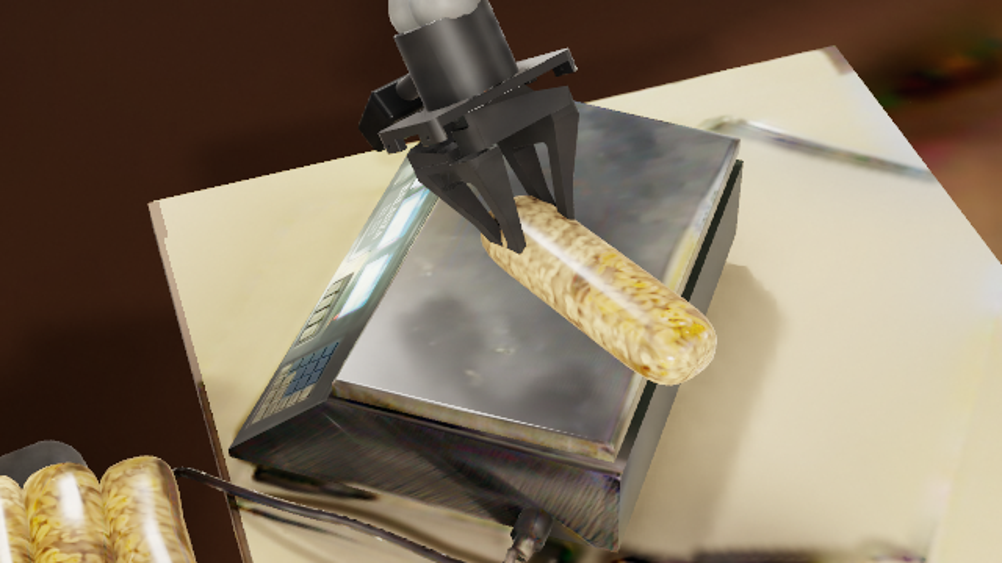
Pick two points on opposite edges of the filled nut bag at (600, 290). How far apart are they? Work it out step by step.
Actual size ≈ 4.8 cm
Edge pixels: (575, 325), (626, 257)
Apparent size = √((626 − 575)² + (325 − 257)²) = 85 px
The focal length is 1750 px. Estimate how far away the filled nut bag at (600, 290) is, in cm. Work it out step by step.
Distance = focal length × actual size / apparent size = 1750 × 4.8 / 85 = 98.8 cm
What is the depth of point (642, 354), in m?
0.926
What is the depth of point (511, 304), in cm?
108.3
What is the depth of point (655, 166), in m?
1.179
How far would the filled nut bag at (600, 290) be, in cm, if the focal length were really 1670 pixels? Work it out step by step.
Distance = focal length × actual size / apparent size = 1670 × 4.8 / 85 = 94.3 cm
